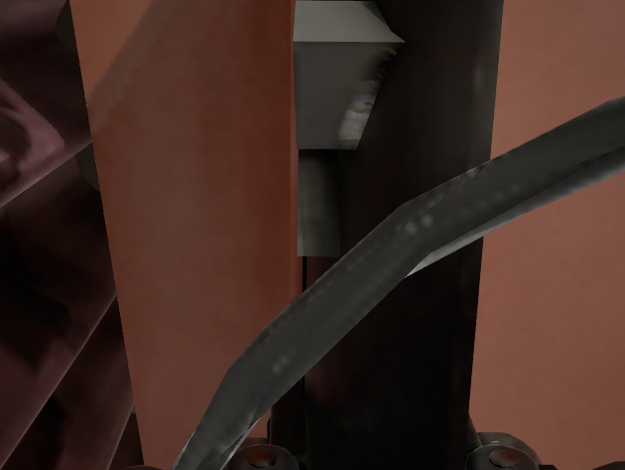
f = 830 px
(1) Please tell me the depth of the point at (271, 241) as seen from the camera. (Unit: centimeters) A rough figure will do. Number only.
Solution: 52
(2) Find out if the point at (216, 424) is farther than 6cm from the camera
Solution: yep
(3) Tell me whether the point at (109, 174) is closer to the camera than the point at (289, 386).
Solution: nope
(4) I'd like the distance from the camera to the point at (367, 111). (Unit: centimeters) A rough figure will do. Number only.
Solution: 12
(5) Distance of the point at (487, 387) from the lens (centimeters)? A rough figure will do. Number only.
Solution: 55
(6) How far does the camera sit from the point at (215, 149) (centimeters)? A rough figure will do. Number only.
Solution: 51
